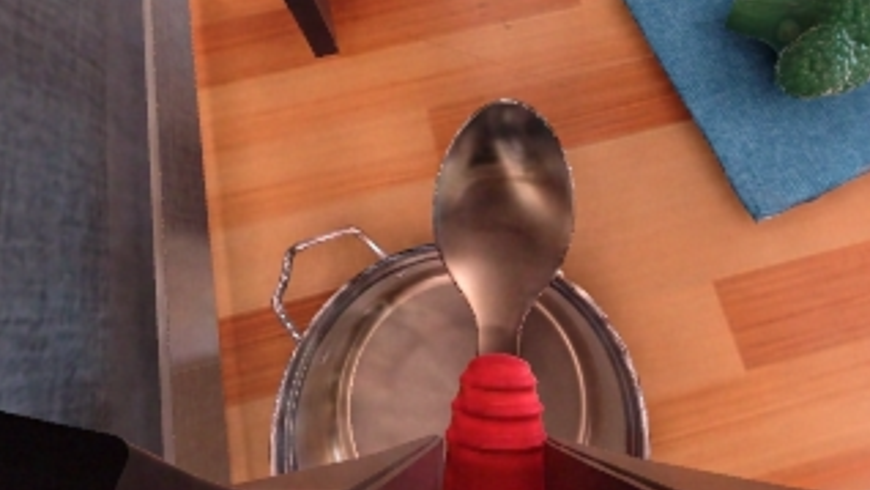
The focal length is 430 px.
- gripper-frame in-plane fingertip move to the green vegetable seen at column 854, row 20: Right 118 mm, up 90 mm
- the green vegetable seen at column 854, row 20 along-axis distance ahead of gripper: 76 mm
